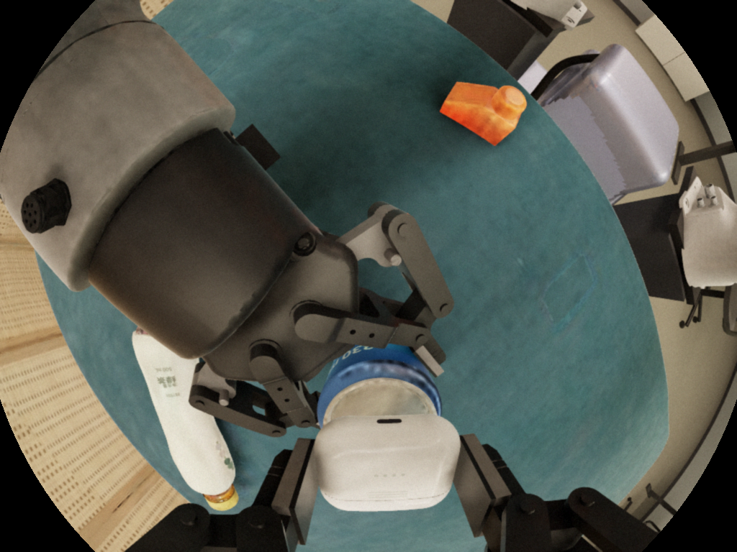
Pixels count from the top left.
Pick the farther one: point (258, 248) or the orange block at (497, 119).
orange block at (497, 119)
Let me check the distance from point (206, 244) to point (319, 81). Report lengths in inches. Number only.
9.3
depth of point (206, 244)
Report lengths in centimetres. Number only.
5.7
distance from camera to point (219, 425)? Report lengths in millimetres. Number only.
228
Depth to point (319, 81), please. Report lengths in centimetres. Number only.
20.8
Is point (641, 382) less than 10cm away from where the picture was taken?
no
